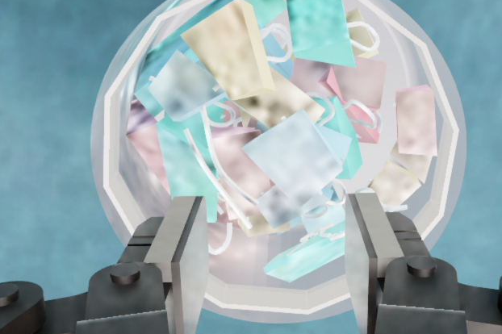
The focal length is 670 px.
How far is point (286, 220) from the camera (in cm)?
20.3
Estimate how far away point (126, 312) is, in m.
0.102
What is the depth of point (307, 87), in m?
0.200
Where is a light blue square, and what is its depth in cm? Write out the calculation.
Pixel: (317, 164)
Opposite edges: (277, 186), (330, 146)
Apparent size = sqrt((330 - 277)**2 + (186 - 146)**2) = 66 px
True size ~ 1.9 cm
Distance = focal length * true size / apparent size = 670 * 1.9 / 66 = 19.3 cm
